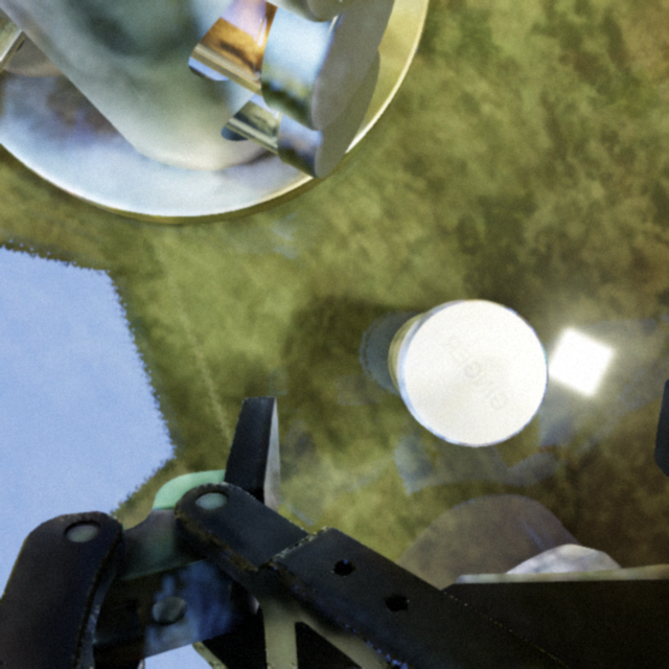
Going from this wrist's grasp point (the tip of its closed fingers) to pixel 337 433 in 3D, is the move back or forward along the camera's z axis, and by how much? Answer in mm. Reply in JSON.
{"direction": "forward", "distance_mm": 127}

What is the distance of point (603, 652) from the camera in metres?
0.081

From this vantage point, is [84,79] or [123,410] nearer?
[84,79]

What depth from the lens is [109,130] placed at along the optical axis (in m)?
0.266

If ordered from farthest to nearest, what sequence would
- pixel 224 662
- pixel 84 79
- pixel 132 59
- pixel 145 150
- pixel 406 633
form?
pixel 145 150 > pixel 84 79 > pixel 132 59 > pixel 224 662 > pixel 406 633

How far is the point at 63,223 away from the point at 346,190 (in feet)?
0.386

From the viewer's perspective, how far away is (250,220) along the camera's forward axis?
0.293 metres

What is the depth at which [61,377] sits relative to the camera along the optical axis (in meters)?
0.291

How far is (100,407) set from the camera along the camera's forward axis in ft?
0.957

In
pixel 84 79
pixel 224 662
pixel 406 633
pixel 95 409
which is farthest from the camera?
pixel 95 409

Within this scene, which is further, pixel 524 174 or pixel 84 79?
pixel 524 174

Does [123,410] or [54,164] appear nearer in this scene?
[54,164]

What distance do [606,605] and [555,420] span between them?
219 mm

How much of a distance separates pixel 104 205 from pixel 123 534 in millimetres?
191

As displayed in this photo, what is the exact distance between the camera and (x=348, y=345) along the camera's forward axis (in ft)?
0.968

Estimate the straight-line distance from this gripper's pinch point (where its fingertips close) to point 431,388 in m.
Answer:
0.041

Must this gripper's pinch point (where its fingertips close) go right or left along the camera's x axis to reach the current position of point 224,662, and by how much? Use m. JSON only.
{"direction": "left", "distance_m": 0.045}

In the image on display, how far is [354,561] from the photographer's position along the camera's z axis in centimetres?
8.7

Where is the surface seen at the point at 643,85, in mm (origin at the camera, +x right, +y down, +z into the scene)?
(131, -106, 299)

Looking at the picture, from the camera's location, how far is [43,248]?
29.0cm

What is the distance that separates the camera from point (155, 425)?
292 millimetres

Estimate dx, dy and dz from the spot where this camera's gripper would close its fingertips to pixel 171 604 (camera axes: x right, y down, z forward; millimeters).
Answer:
(-54, 26, -59)

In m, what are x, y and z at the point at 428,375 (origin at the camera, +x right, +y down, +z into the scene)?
(0.028, 0.012, 0.209)

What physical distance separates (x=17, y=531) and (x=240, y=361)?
0.380 ft

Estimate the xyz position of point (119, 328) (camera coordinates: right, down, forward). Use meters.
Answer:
(-0.089, -0.002, 0.292)

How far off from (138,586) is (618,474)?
0.816 ft

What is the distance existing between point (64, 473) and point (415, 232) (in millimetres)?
177
